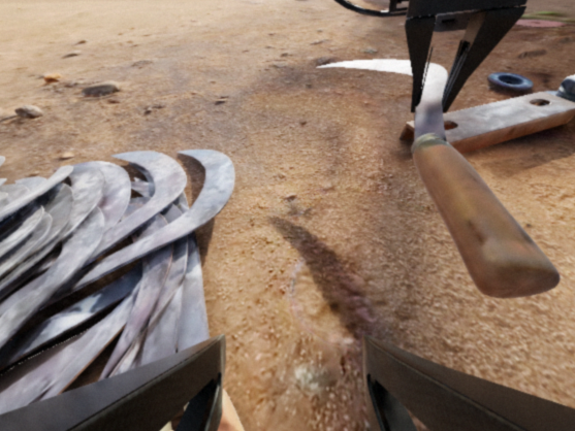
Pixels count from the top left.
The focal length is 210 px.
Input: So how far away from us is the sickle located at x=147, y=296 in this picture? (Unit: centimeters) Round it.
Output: About 20 cm.
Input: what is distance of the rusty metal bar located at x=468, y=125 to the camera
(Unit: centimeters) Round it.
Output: The camera is 35 cm from the rusty metal bar located at x=468, y=125.
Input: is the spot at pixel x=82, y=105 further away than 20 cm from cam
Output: Yes
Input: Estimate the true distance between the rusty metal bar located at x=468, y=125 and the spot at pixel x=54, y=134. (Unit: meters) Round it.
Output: roughly 0.78 m
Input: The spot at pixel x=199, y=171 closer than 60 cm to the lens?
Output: Yes
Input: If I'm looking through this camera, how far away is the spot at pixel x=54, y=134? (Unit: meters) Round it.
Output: It's about 0.41 m away.
